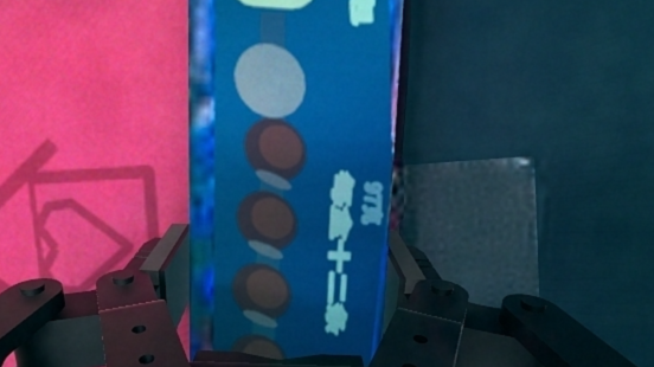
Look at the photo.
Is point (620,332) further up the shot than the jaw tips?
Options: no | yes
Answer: no
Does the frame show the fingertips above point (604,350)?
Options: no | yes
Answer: yes
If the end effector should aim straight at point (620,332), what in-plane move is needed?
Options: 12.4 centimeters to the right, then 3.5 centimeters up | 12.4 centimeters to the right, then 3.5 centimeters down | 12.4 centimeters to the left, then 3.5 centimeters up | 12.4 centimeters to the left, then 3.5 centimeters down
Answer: 12.4 centimeters to the right, then 3.5 centimeters down
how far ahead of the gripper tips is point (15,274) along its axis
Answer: 1.1 centimeters
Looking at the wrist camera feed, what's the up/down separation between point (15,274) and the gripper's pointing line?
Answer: 1.2 centimeters down
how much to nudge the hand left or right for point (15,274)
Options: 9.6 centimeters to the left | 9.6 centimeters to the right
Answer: 9.6 centimeters to the left
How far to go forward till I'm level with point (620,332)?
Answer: 1.3 centimeters
